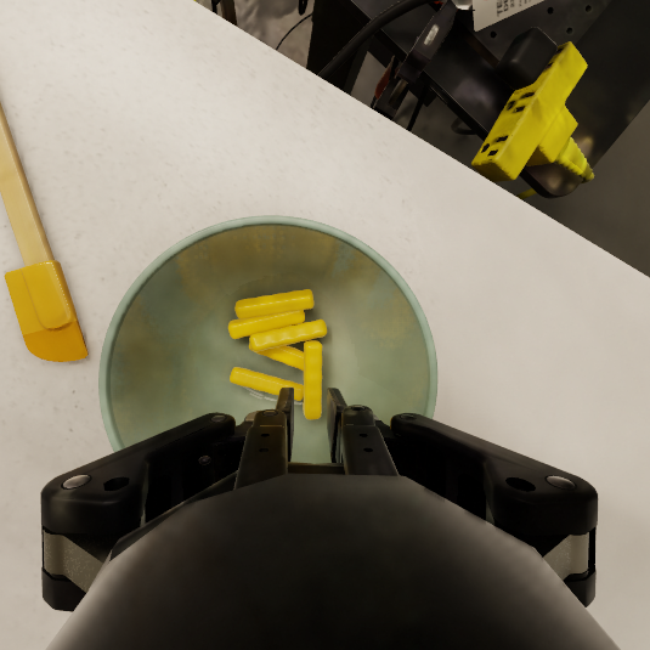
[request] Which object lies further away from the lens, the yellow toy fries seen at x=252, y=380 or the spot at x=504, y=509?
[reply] yellow toy fries seen at x=252, y=380
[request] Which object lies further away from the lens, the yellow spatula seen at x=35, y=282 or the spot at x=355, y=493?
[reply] yellow spatula seen at x=35, y=282
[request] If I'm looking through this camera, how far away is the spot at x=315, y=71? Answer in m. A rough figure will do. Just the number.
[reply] 0.56
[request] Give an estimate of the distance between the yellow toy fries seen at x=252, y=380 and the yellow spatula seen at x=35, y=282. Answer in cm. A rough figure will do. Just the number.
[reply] 16
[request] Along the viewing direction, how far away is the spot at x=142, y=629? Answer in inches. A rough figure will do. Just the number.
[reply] 1
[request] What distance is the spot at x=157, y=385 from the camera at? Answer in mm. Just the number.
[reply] 197
